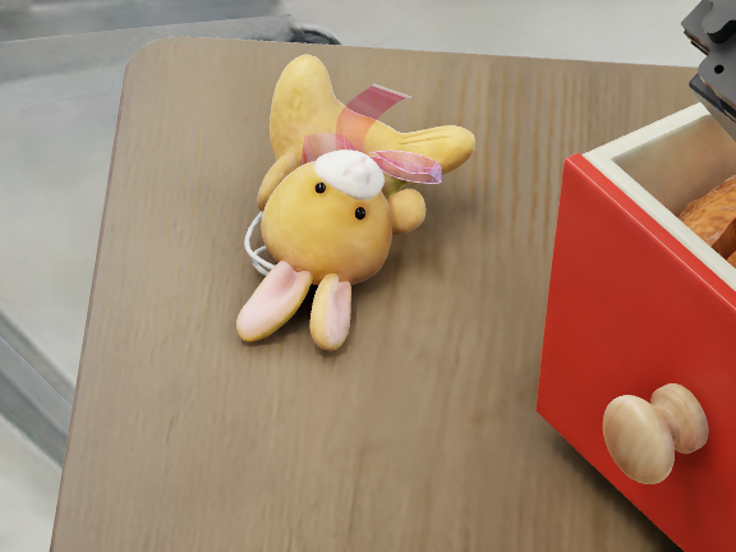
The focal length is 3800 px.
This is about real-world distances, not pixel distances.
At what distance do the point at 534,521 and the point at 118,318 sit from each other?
136mm

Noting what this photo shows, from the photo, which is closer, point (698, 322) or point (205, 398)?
point (698, 322)

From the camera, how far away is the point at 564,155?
1114 millimetres

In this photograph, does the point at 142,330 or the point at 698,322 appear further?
the point at 142,330

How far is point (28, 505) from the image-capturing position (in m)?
2.003

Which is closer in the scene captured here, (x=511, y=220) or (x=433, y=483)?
(x=433, y=483)

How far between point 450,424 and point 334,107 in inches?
4.12

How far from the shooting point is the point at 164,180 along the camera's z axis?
1100 millimetres

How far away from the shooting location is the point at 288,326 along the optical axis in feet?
3.462

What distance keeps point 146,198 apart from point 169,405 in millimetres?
86

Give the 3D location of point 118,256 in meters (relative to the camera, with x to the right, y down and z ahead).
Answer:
(-0.071, -0.006, 1.075)

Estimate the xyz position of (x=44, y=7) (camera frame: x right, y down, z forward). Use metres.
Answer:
(-0.198, -0.165, 2.325)

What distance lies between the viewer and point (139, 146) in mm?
1111

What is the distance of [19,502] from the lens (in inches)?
78.89

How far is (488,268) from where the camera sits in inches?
42.35

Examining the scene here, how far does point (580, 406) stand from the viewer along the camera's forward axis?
0.997m

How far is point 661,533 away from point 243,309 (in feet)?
0.445

